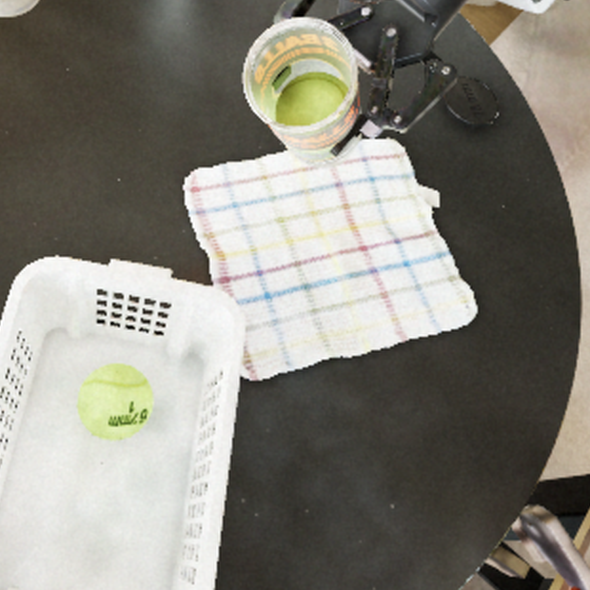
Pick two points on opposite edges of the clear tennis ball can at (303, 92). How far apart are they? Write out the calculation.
Actual span ≈ 7.5 cm
Edge pixels: (245, 92), (359, 92)
Span in pixels = 359 − 245 = 114 px
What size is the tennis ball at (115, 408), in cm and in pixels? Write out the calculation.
Actual span ≈ 6.5 cm
Edge pixels: (115, 363), (115, 441)
Span in pixels = 441 − 363 = 78 px
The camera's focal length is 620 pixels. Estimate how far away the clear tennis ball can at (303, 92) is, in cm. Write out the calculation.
Distance from the camera = focal length × actual span ÷ span in pixels = 620 × 7.5 ÷ 114 = 40.8 cm
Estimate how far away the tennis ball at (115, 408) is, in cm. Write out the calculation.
Distance from the camera = focal length × actual span ÷ span in pixels = 620 × 6.5 ÷ 78 = 51.7 cm
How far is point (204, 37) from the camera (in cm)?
80.0
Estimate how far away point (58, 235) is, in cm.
64.8
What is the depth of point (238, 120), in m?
0.753
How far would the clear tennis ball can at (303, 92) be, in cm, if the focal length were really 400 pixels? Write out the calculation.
Distance from the camera = focal length × actual span ÷ span in pixels = 400 × 7.5 ÷ 114 = 26.3 cm
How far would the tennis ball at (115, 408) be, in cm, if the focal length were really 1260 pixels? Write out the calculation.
Distance from the camera = focal length × actual span ÷ span in pixels = 1260 × 6.5 ÷ 78 = 105.0 cm
